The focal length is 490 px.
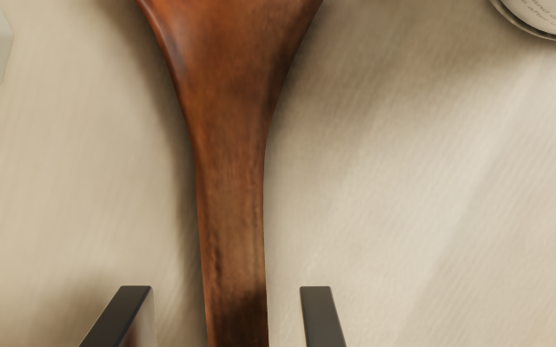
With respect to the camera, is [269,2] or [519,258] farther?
[519,258]

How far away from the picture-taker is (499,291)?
135mm

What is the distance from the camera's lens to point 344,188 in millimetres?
129

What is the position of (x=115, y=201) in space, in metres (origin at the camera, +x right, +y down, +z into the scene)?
(-0.043, 0.008, 0.131)

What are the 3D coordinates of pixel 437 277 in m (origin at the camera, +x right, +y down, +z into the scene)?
(0.044, 0.028, 0.134)

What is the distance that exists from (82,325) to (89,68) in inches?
2.85

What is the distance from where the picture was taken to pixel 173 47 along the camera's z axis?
0.356 feet

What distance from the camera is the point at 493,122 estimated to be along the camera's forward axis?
0.409 feet

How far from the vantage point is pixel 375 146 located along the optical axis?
127 millimetres

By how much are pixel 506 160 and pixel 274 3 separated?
2.80 inches

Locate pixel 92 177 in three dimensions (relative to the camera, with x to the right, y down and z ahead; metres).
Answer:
(-0.049, 0.001, 0.130)

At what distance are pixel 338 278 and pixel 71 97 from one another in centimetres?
8.5

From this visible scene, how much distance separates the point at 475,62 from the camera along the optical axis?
0.12 meters

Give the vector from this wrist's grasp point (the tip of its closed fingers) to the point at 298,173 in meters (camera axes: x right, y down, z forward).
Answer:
(0.017, -0.035, 0.015)

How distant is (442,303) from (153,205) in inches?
3.30

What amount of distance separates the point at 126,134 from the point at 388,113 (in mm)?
68

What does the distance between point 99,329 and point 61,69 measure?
0.07 metres

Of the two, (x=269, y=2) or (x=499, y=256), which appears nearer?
(x=269, y=2)

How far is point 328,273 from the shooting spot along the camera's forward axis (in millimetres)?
135

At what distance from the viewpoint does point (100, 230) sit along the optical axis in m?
0.13

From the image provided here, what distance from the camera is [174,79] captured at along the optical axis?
110 millimetres

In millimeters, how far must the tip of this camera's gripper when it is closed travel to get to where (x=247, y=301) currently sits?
10

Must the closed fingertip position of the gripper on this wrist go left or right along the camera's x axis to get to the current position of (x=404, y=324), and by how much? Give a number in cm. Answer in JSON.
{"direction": "right", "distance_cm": 4.7}
